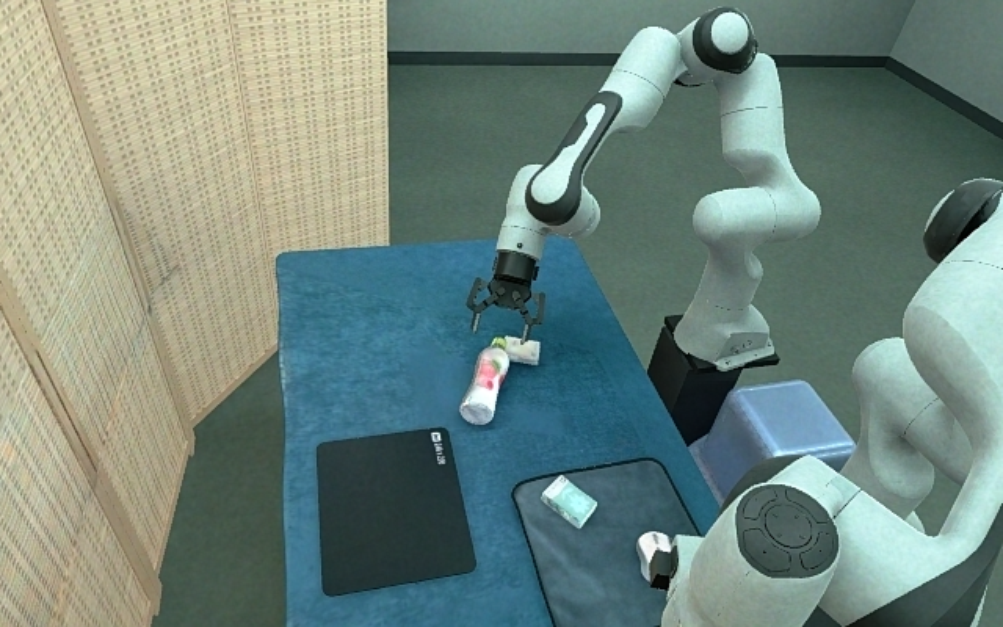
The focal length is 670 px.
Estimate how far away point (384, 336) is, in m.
1.44
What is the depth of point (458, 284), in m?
1.59
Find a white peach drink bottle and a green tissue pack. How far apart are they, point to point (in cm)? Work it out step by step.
White peach drink bottle: pixel (483, 376), depth ~ 129.4 cm
Green tissue pack: pixel (572, 511), depth ~ 112.9 cm
Offset in the image plane ~ 26.1 cm
Depth offset = 129.4 - 112.9 = 16.5 cm
Straight-line distance = sqrt(offset in the image plane**2 + depth offset**2) = sqrt(26.1**2 + 16.5**2) = 30.9 cm
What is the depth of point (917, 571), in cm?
48.8
